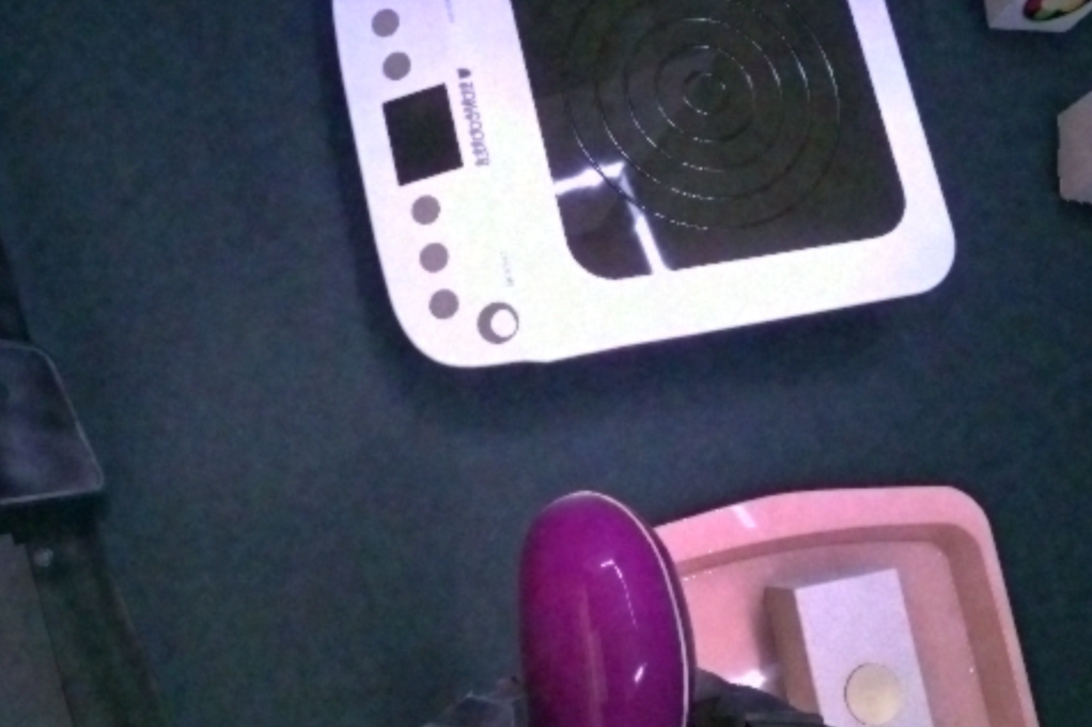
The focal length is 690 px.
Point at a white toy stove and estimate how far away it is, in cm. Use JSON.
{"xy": [526, 196], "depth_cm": 20.5}
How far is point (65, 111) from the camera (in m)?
0.222
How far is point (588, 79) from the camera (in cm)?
21.3
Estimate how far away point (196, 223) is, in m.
0.223
